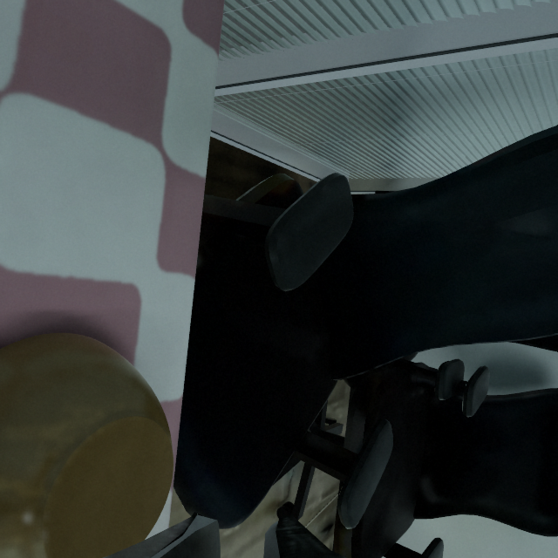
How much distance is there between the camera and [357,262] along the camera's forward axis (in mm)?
1046

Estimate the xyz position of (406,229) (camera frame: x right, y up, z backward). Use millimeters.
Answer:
(257, 99, -1009)

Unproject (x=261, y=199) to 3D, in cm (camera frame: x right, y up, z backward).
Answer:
(-3.0, 14.2, -89.2)

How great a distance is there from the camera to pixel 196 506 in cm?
87.1

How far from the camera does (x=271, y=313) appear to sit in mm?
935

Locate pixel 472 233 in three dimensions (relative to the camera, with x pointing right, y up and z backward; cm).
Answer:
(40.0, 9.4, -103.2)

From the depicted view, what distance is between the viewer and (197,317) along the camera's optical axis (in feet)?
2.54

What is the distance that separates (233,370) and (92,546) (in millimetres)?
666

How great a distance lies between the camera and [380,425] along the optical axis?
1028 millimetres

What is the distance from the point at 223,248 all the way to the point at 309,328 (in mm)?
337

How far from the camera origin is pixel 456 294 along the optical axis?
110.1 cm

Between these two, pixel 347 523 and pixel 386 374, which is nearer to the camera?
pixel 347 523

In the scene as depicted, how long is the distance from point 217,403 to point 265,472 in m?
0.23

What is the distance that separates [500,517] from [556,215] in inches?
44.13

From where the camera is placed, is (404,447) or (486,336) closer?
(486,336)

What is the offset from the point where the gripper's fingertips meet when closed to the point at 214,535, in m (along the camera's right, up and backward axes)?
(-0.005, -0.003, 0.004)

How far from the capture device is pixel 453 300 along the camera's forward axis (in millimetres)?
1106

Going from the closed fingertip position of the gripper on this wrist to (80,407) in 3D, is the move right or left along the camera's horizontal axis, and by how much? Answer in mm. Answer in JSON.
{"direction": "left", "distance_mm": 72}

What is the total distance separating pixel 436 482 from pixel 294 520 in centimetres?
177.8

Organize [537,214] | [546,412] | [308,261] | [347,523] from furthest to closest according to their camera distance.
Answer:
[546,412]
[537,214]
[347,523]
[308,261]

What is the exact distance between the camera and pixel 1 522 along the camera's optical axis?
18.0cm

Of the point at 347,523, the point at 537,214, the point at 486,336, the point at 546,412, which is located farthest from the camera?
the point at 546,412

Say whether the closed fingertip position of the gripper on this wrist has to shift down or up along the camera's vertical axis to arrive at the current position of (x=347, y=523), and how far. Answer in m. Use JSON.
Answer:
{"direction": "down", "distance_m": 0.408}

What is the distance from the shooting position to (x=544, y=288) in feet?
3.65

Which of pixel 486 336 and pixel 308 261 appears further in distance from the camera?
pixel 486 336

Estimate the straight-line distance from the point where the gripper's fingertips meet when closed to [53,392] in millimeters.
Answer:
132

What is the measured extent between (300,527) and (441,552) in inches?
66.97
